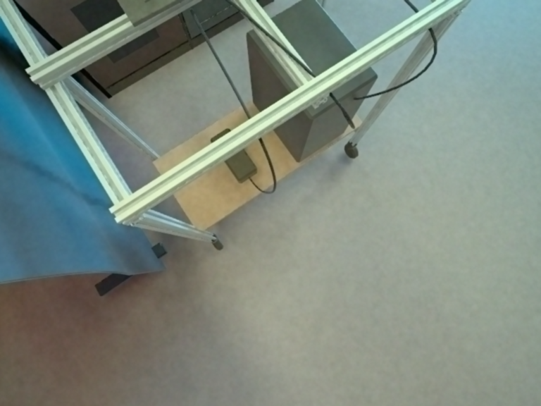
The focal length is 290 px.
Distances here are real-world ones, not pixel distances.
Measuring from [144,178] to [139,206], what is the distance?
0.684 meters

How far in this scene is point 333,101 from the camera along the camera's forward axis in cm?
53.2

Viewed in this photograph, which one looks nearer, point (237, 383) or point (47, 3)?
point (47, 3)

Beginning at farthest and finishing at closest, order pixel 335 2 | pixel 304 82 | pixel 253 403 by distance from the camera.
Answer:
1. pixel 335 2
2. pixel 253 403
3. pixel 304 82

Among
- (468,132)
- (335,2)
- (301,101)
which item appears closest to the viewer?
(301,101)

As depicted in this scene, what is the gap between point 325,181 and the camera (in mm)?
951

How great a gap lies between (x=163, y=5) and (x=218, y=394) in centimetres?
93.1

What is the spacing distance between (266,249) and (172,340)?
38.6 cm

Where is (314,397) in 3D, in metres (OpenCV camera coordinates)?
(0.127, 0.564, 0.837)

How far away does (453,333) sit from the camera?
2.854 feet

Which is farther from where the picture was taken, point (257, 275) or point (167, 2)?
point (257, 275)

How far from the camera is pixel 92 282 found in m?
0.890

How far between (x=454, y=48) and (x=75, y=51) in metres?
1.190

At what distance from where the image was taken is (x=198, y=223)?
752 mm

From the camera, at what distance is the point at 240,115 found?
80.6cm

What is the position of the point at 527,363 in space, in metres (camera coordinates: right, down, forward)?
(0.761, 0.475, 0.857)

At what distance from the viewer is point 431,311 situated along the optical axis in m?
0.881

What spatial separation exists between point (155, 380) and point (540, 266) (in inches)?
48.27

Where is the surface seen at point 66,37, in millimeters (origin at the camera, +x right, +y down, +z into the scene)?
(-526, -426, 745)

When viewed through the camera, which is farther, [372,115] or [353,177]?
[353,177]

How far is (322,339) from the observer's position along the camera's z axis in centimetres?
86.5

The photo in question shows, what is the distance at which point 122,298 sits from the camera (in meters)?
0.882

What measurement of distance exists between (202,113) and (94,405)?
944 mm
